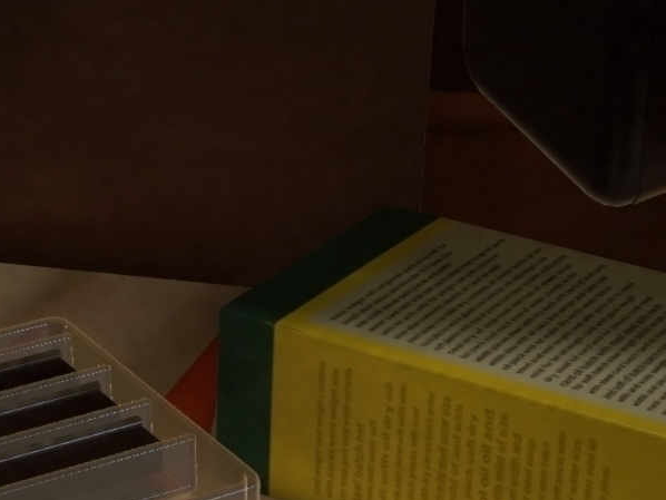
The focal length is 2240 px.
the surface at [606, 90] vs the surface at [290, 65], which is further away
The surface at [290, 65].
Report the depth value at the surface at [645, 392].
Approx. 28.3 centimetres.
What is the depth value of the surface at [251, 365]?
Approx. 30.3 centimetres.
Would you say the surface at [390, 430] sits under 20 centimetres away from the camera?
No.
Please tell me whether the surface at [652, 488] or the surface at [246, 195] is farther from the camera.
The surface at [246, 195].
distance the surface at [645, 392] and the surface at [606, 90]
Approx. 13.5 centimetres.
